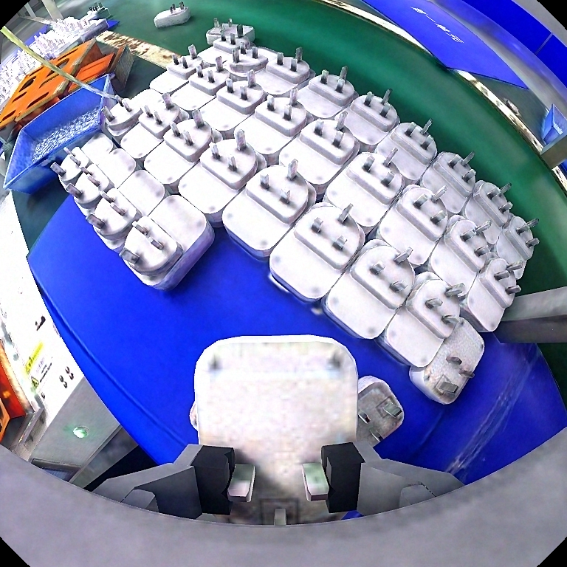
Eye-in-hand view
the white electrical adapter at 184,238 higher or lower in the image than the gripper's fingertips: Higher
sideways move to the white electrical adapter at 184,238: Left by 0.08 m
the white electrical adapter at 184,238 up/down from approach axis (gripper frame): Up by 0.12 m
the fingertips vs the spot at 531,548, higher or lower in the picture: Higher
